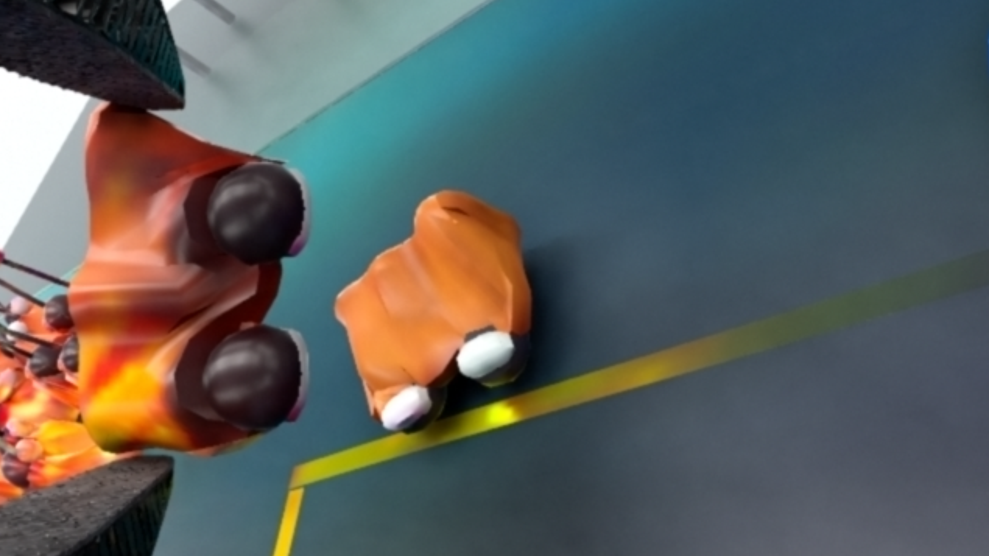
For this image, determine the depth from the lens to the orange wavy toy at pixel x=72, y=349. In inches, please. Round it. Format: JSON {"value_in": 15}
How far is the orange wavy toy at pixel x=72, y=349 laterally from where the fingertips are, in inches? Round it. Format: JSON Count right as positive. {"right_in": -6}
